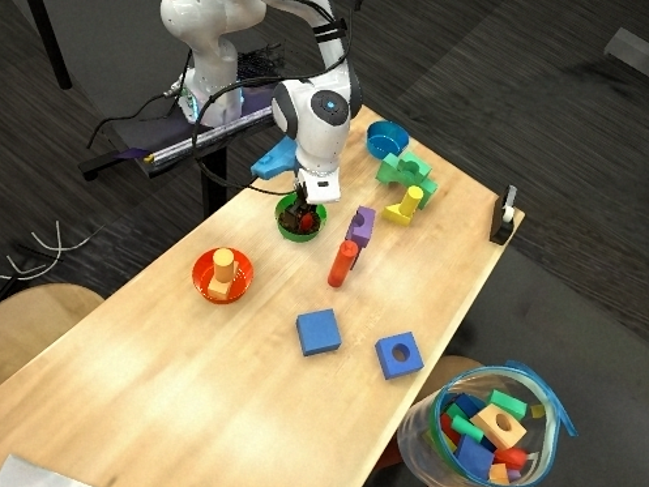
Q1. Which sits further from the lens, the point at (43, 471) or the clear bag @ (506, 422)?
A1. The clear bag @ (506, 422).

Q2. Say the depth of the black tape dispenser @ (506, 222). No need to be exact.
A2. 1.1 metres.

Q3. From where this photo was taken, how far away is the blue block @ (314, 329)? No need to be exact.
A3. 0.9 metres.

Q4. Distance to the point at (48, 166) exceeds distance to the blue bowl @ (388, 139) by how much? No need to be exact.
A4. 0.9 metres.

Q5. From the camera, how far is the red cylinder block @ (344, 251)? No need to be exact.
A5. 0.9 metres.

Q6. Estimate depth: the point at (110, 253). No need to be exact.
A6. 2.0 metres.

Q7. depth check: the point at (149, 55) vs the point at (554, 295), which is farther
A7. The point at (554, 295).

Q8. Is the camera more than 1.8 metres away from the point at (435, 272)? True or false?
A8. False.

